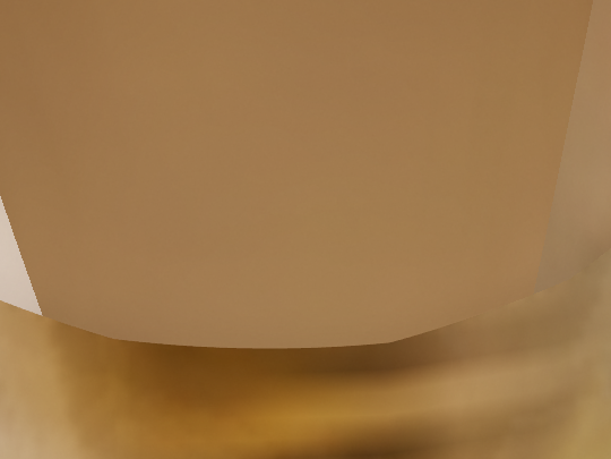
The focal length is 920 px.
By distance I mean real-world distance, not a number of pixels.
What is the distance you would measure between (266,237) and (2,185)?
1.3 centimetres

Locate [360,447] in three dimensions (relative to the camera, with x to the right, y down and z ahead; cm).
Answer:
(0.1, 0.5, 2.1)

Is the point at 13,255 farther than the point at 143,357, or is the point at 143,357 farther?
the point at 13,255

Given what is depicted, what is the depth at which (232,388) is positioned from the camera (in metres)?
0.019

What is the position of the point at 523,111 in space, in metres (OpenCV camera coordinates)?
(0.008, -0.005, 0.036)

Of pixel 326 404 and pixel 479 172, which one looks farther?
pixel 479 172

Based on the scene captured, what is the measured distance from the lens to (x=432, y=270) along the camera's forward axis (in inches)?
1.81

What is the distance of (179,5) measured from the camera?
34mm

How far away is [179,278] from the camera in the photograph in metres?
0.047

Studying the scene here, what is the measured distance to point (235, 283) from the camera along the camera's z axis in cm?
4.8

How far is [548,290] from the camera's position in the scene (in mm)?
17

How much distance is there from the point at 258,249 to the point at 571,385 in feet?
0.087

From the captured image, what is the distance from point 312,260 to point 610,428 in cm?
2.5

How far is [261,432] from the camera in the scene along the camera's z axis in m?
0.020

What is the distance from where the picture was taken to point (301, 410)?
0.064 ft

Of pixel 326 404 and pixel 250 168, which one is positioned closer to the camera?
pixel 326 404

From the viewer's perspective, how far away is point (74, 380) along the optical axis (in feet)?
0.061

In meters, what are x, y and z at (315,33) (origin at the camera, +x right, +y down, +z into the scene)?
(0.000, -0.007, 0.035)
